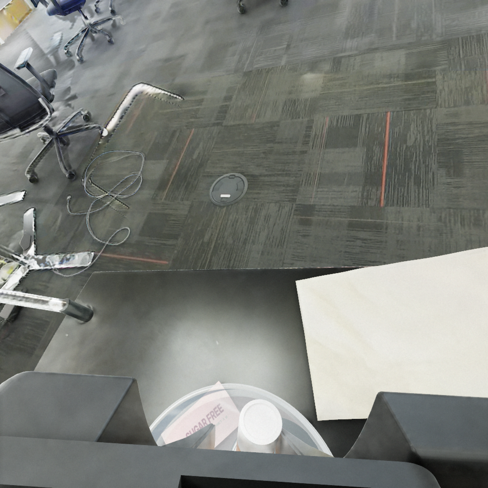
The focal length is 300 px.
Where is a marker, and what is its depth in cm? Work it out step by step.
Pixel: (260, 432)
Edge pixels: (238, 424), (281, 428)
Apparent size = sqrt((281 - 238)^2 + (428 - 424)^2) = 43 px
Real size: about 1.8 cm
Distance from the camera = focal length * real size / apparent size = 300 * 1.8 / 43 = 12.6 cm
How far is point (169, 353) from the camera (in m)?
0.272
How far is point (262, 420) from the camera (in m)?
0.126
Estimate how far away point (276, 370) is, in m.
0.237
